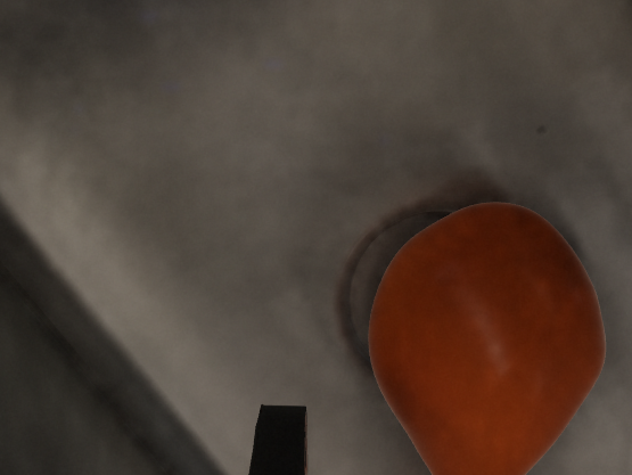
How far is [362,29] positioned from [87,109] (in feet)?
0.18

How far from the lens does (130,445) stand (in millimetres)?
212

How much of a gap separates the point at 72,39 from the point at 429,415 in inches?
3.86

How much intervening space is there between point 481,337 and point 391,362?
0.02 metres

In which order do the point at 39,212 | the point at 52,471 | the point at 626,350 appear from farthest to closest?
the point at 626,350, the point at 39,212, the point at 52,471

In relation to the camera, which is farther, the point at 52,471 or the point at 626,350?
the point at 626,350

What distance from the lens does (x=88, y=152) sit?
0.658 ft

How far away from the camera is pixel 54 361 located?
0.20 meters

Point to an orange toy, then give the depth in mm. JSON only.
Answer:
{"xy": [477, 347], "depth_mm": 194}

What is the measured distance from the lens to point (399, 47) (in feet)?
0.67

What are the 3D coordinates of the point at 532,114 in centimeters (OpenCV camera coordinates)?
(4.4, -2.5, 21.2)

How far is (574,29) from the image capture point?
209 mm

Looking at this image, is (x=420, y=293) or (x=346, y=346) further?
(x=346, y=346)

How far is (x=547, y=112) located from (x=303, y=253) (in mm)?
57

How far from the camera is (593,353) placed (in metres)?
0.20

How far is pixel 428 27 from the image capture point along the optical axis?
204 mm

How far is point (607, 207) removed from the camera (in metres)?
0.22

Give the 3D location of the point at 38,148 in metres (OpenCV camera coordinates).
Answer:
(-0.053, -0.017, 0.199)
